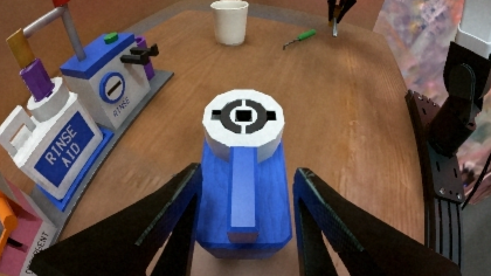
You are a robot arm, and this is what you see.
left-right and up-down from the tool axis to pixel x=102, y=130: Left: 0.201 meters, down: 0.057 meters
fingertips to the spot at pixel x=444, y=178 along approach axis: 0.048 meters
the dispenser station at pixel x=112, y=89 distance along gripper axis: 0.133 meters
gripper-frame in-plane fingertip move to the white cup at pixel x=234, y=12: Left: 0.030 meters, up: 0.076 meters
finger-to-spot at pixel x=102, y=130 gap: 0.244 meters
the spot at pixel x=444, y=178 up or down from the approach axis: Down
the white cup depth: 0.343 meters
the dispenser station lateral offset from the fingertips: Left: 0.167 meters
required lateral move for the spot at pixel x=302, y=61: Right
